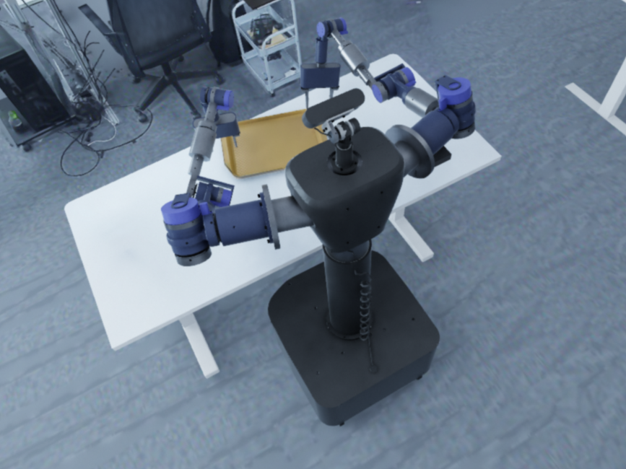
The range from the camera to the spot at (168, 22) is 10.0ft.
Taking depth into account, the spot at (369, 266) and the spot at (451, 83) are 2.1ft apart.
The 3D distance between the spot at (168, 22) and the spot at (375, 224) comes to 7.3ft.
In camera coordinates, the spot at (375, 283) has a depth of 7.3ft.
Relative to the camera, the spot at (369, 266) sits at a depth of 5.6ft.
